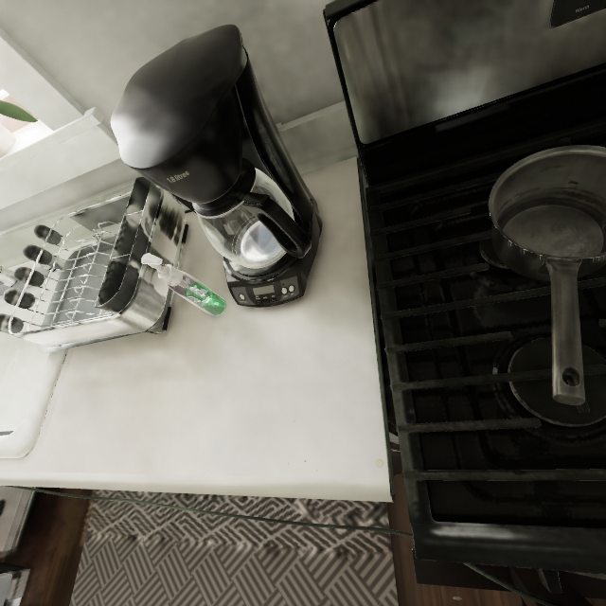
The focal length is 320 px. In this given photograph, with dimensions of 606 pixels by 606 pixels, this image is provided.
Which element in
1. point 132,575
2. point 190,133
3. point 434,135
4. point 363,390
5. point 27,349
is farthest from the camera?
point 132,575

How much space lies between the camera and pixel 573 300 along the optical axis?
30.5 cm

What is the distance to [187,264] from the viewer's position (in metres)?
0.72

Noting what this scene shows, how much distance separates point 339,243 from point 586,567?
1.638 ft

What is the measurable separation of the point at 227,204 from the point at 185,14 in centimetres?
30.8

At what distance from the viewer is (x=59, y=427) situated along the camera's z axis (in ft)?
2.16

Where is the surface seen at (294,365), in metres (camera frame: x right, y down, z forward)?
(-0.015, 0.103, 0.520)

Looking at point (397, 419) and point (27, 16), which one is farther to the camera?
point (27, 16)

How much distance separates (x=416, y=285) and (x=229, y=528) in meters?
1.35

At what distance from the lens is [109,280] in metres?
0.57

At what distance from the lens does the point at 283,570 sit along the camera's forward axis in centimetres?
118.5

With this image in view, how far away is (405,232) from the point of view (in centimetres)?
54.8

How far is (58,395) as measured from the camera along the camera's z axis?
27.54 inches

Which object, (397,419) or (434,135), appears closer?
(397,419)

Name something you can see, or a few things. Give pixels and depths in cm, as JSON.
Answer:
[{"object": "black coffee maker", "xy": [208, 130], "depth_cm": 35.8}, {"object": "soap bottle", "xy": [201, 300], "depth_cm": 56.2}, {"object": "potted plant", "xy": [12, 113], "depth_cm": 64.7}, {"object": "glass coffee carafe", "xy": [261, 229], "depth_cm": 48.5}, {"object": "silver pot", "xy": [554, 208], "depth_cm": 43.2}, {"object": "dish rack", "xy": [134, 222], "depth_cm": 64.6}]

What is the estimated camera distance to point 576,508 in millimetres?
333

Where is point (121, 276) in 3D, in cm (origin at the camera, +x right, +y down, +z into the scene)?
(-33.9, -5.0, 59.7)

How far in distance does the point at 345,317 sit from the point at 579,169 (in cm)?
35.3
